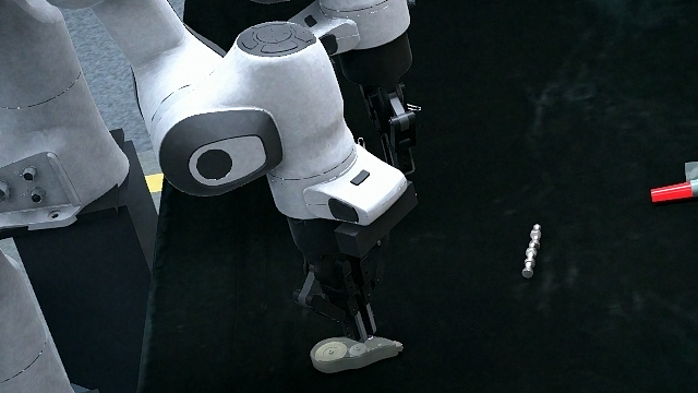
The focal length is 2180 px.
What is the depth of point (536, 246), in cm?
224.2
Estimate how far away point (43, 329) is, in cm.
206.8
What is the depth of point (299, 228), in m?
2.052
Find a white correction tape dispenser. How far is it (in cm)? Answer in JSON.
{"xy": [332, 360], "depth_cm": 215.2}
